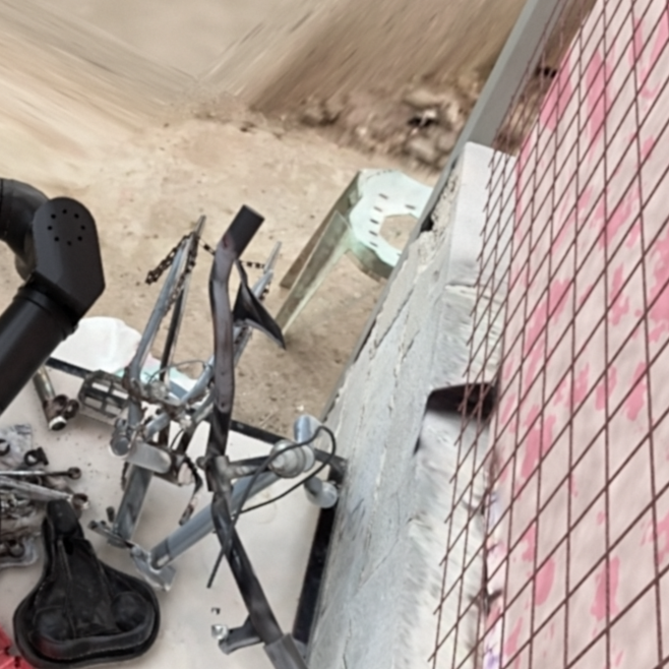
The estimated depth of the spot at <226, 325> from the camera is 45 in.
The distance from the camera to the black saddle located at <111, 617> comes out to 54 in.
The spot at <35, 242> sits 46 in from the camera.
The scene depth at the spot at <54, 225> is 46 in.
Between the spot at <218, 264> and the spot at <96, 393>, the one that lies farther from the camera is the spot at <96, 393>.
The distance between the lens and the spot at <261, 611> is 43 in.
